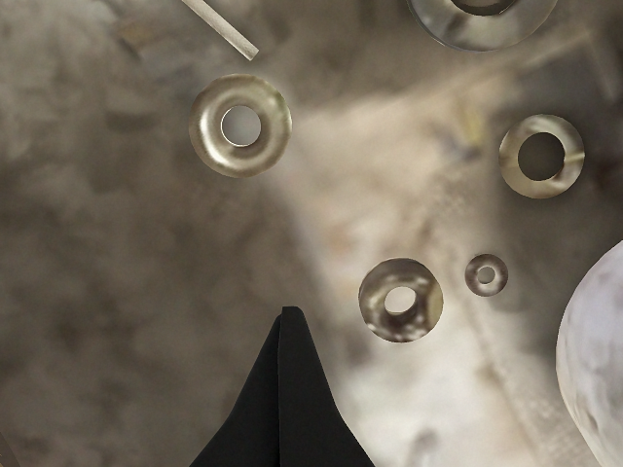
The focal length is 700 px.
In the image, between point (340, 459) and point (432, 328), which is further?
point (432, 328)

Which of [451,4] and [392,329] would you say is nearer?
[451,4]

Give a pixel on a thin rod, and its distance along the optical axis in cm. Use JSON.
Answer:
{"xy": [200, 10], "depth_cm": 26.6}

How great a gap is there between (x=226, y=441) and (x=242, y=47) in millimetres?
205

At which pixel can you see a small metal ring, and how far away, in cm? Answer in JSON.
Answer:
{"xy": [232, 155], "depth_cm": 27.1}

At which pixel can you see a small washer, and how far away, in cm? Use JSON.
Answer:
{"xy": [485, 260], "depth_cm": 28.8}

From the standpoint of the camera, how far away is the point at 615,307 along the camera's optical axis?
9.94 inches

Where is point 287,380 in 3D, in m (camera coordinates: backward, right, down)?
(-0.099, -0.003, 0.021)

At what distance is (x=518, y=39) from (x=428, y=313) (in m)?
0.11

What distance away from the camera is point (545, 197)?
28.3cm

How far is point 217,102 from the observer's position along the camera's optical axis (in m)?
0.27

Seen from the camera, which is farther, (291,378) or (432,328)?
(432,328)

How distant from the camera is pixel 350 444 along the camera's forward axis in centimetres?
8.5

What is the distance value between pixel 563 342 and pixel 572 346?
0.01 m

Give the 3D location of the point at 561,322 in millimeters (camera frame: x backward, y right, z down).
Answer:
(-296, 106, 38)

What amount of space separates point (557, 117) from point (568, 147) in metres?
0.01

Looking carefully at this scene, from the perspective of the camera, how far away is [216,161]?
27.1 centimetres

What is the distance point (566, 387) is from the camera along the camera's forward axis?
11.24 inches

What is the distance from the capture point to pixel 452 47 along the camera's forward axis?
0.887ft

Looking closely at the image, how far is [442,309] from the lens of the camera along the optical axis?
28.4 centimetres
